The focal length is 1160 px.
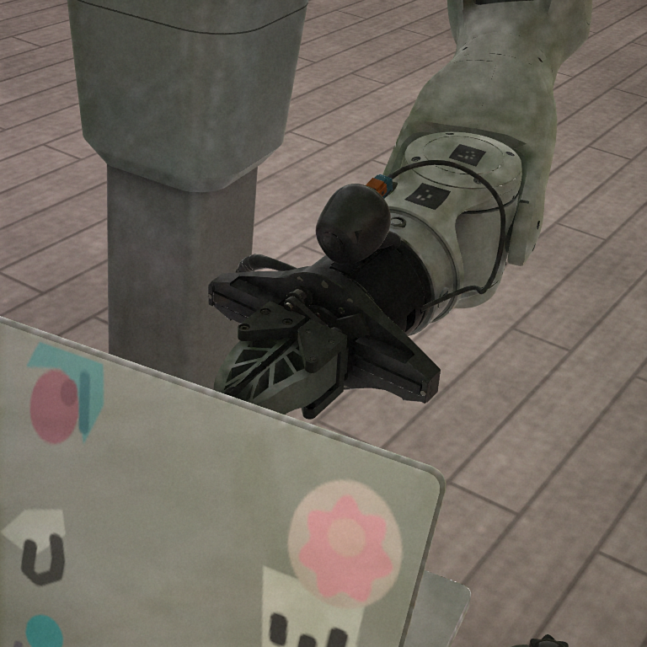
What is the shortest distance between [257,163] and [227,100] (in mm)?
93

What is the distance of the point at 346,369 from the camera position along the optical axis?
648 mm

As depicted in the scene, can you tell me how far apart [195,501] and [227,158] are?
0.393 m

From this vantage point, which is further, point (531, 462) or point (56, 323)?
point (56, 323)

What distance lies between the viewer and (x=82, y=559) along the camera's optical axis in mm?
619

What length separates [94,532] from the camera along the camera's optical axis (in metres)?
0.613

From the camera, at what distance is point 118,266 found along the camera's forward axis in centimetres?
101.9

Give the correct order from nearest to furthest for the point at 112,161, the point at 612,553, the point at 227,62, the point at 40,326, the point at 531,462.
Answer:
the point at 227,62
the point at 112,161
the point at 612,553
the point at 531,462
the point at 40,326

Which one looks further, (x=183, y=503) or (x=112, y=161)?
(x=112, y=161)

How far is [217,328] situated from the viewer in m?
1.046

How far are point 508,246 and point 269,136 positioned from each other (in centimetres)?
27.7

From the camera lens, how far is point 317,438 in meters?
0.557

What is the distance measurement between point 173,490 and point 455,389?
175.0cm

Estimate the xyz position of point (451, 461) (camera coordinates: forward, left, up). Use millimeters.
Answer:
(2109, -233, -250)

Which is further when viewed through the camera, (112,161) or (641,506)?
(641,506)

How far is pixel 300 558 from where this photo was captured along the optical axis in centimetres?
57.2

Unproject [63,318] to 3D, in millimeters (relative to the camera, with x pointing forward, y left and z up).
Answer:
(2402, 536, 11)

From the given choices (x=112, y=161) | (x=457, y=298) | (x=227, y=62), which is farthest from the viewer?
(x=112, y=161)

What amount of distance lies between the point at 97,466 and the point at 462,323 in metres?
1.968

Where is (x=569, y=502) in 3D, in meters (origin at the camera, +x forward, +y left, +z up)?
(2.039, -0.430, -0.314)

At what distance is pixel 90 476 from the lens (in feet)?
1.993

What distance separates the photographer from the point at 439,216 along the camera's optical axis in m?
0.702

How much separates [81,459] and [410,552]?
0.181 meters
